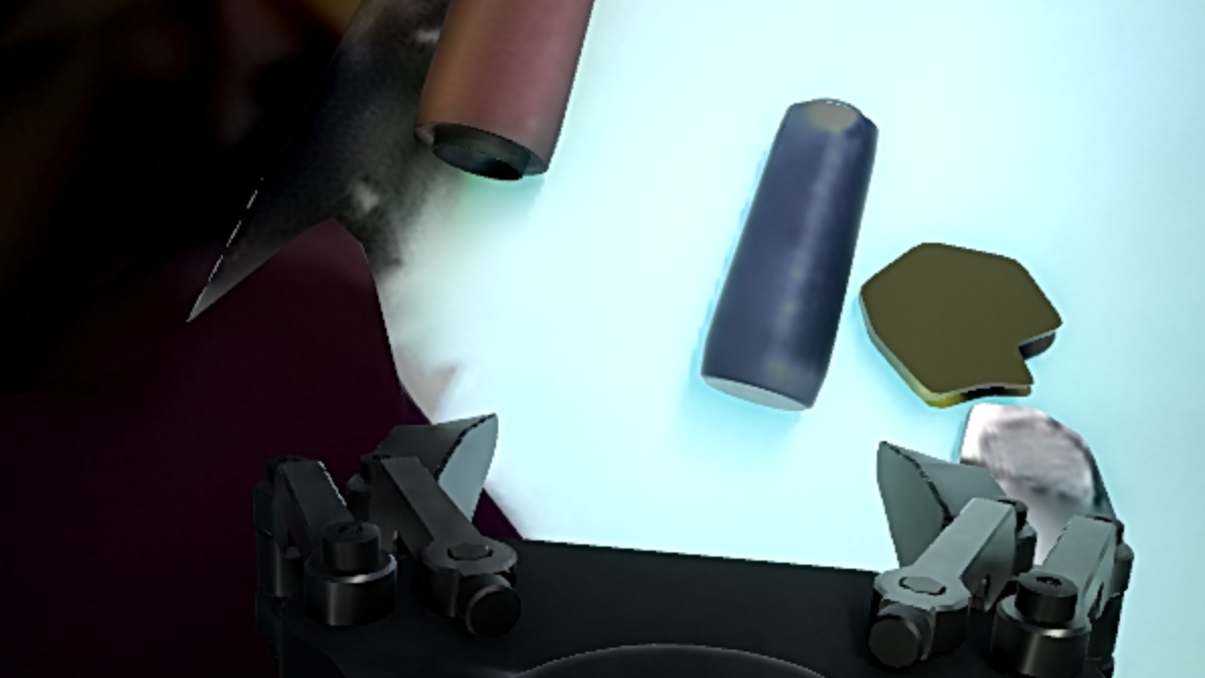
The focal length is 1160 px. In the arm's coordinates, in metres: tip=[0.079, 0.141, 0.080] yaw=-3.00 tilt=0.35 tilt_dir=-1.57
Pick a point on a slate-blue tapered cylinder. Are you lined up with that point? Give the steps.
Slate-blue tapered cylinder: at (805, 276)
Spot straight below the gripper: (652, 455)
Gap right in the picture ≈ 0.045 m
Gap up in the picture ≈ 0.061 m
Picture right, in the arm's axes = (cos(yaw), sin(yaw)) = (cos(-3.00), sin(-3.00)) = (-0.990, -0.141)
Picture up, in the arm's axes = (-sin(yaw), cos(yaw)) = (0.141, -0.990)
Move = gap right × picture right + gap up × picture up = 0.045 × (-0.990, -0.141) + 0.061 × (0.141, -0.990) = (-0.036, -0.067) m
Target = tip + move = (0.079, 0.141) + (-0.036, -0.067) = (0.043, 0.074) m
Length of the move = √((-0.036)² + (-0.067)²) = 0.076 m
Lined up (within 0.02 m)? 0.076 ≥ 0.02, so no
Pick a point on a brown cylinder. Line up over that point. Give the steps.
Brown cylinder: at (517, 114)
Spot straight below the gripper: (652, 455)
Gap right in the picture ≈ -0.054 m
Gap up in the picture ≈ 0.107 m
Picture right, in the arm's axes = (cos(yaw), sin(yaw)) = (cos(-3.00), sin(-3.00)) = (-0.990, -0.141)
Picture up, in the arm's axes = (-sin(yaw), cos(yaw)) = (0.141, -0.990)
Move = gap right × picture right + gap up × picture up = -0.054 × (-0.990, -0.141) + 0.107 × (0.141, -0.990) = (0.069, -0.098) m
Target = tip + move = (0.079, 0.141) + (0.069, -0.098) = (0.148, 0.043) m
Length of the move = √(0.069² + (-0.098)²) = 0.120 m
Lined up before the move (within 0.02 m)? 0.120 ≥ 0.02, so no
